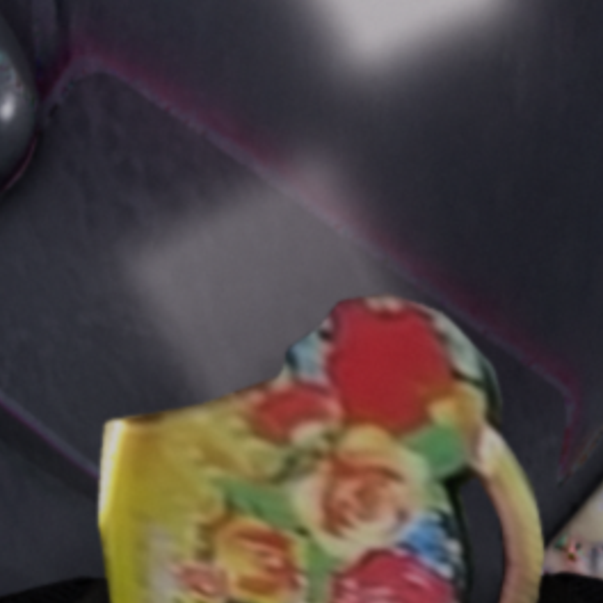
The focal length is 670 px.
[request] Find the distance between point (441, 115) and the camera.
[reply] 177 millimeters
[request] Find the distance between point (204, 288) and the camera.
[reply] 184 millimeters
[request] Range to point (110, 526)?
[reply] 127 millimeters
[request] For this image, is point (35, 576) less than 300 millimeters away from the camera? True or false?
[reply] true
[request] How far are point (110, 526) and point (33, 268) from each other?
[reply] 86 millimeters
[request] Range to point (188, 384)?
[reply] 188 millimeters
[request] Compute the depth of point (90, 521) in camera coordinates.
[reply] 194 millimeters
